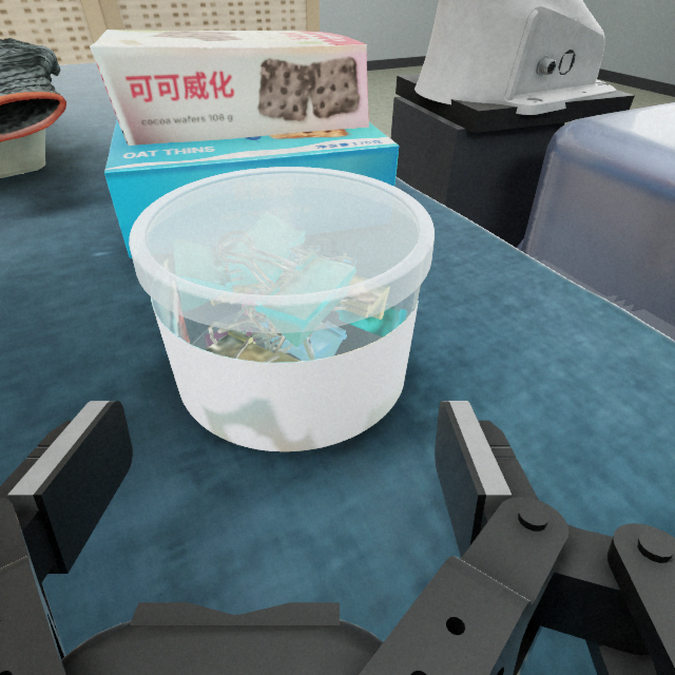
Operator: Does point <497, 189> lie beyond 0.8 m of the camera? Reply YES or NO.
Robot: NO
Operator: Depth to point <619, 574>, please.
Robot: Approximately 7.9 cm.
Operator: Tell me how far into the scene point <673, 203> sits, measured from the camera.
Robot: About 34.8 cm from the camera.
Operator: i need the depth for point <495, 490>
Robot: Around 9.4 cm.
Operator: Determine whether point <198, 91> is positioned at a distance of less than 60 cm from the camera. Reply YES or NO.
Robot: YES
